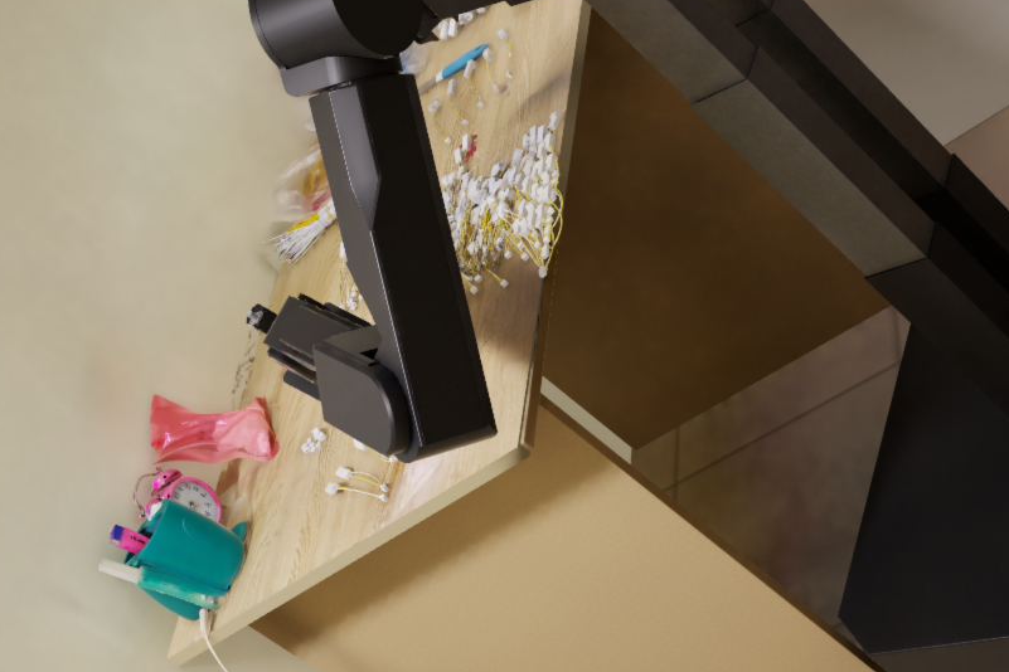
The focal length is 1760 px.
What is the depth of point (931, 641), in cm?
197.4
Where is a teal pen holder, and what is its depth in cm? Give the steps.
Position in the image: (182, 536)
Edges: (161, 605), (205, 516)
Apparent span = √((205 - 161)² + (605 - 516)²) = 99 px
Real span ≈ 11.9 cm
Depth = focal length × real span / apparent span = 1760 × 11.9 / 99 = 211.6 cm
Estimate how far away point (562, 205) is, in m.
2.045
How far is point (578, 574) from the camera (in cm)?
209.5
